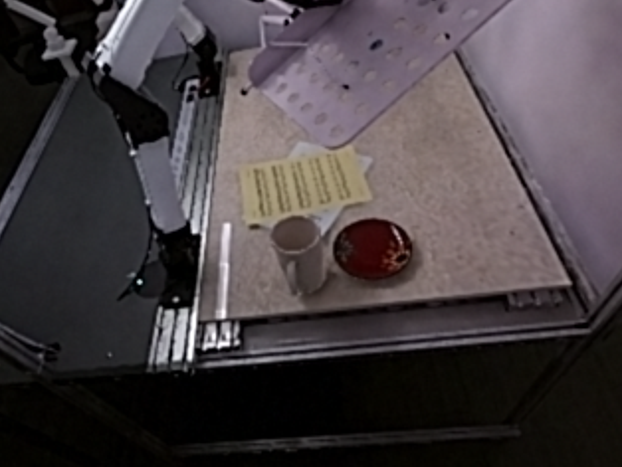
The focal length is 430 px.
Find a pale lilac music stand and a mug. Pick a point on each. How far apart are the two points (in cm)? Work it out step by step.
Pale lilac music stand: pixel (349, 34), depth ≈ 65.8 cm
Mug: pixel (290, 232), depth ≈ 83.9 cm
Difference across the image ≈ 30.0 cm
Depth difference = 83.9 - 65.8 = 18.1 cm
Total distance = sqrt(difference across the image^2 + depth difference^2) = sqrt(30.0^2 + 18.1^2) = 35.0 cm
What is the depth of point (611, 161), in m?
0.697
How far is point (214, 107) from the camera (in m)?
1.337
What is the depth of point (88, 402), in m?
0.969
